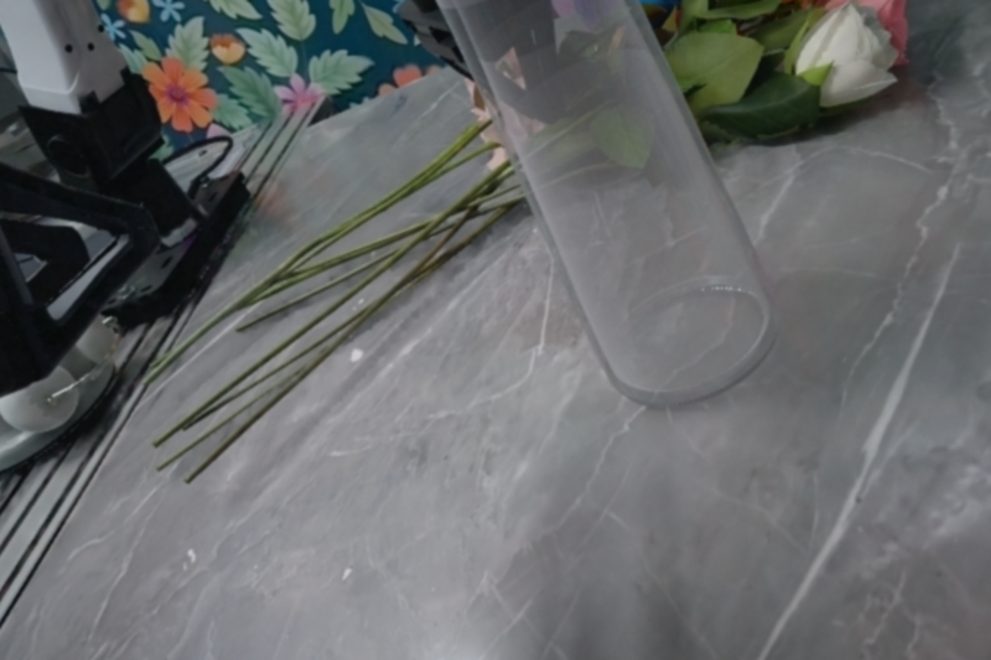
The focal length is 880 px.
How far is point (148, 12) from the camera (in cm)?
97.6
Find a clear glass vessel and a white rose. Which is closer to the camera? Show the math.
Clear glass vessel: pixel (547, 5), depth ≈ 28.6 cm
White rose: pixel (827, 71), depth ≈ 47.7 cm
Compare the depths: 28.6 < 47.7
Answer: clear glass vessel
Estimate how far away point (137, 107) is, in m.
0.693
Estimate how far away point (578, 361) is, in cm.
44.4
